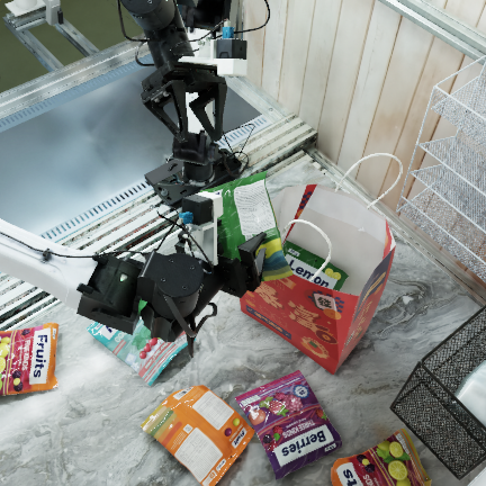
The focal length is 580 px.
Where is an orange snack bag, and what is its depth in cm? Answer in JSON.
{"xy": [223, 431], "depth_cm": 93.8}
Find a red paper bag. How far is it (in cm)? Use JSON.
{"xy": [294, 298], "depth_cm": 89.5}
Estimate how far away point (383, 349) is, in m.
1.056
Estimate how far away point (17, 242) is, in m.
0.702
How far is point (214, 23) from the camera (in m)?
1.060
